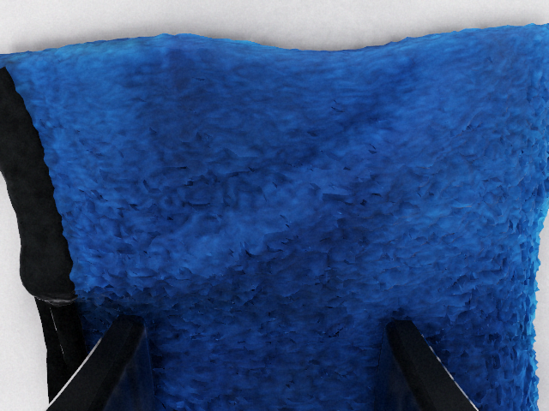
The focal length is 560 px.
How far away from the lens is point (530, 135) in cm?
9.4

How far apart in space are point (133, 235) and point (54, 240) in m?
0.014

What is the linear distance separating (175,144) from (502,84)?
0.180 ft

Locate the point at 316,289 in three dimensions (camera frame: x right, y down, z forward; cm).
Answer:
(0.8, 1.6, 10.5)

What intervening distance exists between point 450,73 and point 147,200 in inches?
2.19

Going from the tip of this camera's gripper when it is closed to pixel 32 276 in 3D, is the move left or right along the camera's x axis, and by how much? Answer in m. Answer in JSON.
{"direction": "left", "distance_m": 0.041}

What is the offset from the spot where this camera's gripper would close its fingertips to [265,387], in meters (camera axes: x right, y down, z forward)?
(-0.001, 0.008, 0.002)

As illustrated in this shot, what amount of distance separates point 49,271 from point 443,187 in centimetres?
7.0

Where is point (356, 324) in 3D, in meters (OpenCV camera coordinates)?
(0.016, 0.023, 0.109)

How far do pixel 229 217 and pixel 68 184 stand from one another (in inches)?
1.15

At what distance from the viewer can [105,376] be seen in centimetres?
8.6

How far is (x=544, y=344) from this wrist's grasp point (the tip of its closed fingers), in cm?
6.2

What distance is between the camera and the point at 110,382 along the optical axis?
3.36 inches

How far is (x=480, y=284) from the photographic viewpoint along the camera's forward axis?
4.13 inches

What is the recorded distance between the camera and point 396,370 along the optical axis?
0.306 ft

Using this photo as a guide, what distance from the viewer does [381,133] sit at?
0.305ft

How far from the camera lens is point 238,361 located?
0.111 metres

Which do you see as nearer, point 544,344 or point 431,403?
point 431,403

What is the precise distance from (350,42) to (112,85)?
4.4 cm

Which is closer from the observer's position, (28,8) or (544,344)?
(28,8)

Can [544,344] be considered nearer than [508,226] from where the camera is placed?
No

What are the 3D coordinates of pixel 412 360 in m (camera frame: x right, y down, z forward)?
(0.023, 0.025, 0.091)

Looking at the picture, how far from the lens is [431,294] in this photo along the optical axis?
0.106 meters

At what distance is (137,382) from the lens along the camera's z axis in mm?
97
